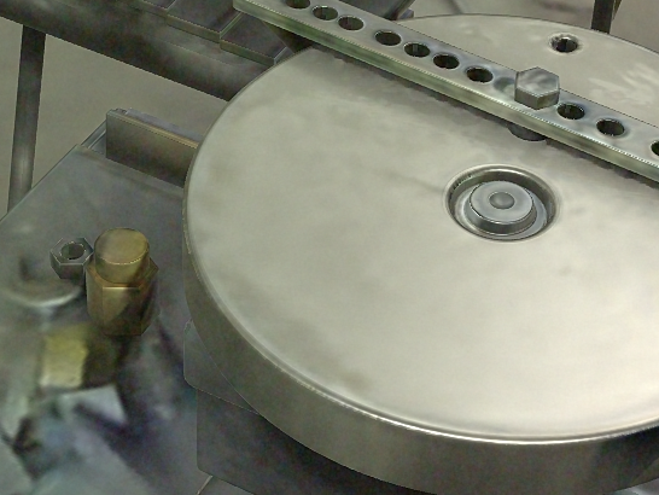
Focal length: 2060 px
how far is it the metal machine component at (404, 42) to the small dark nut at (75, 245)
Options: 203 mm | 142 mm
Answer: 203 mm
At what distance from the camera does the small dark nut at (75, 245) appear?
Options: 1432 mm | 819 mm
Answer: 819 mm
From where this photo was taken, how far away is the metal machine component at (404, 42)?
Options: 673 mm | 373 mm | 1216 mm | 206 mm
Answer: 673 mm
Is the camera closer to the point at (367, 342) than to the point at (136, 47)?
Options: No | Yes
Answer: Yes
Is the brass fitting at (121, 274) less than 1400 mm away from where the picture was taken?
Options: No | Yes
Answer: Yes
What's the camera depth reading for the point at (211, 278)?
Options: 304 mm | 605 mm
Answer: 605 mm
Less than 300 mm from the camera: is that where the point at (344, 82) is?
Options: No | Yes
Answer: No
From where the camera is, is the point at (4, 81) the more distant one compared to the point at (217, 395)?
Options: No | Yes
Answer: Yes
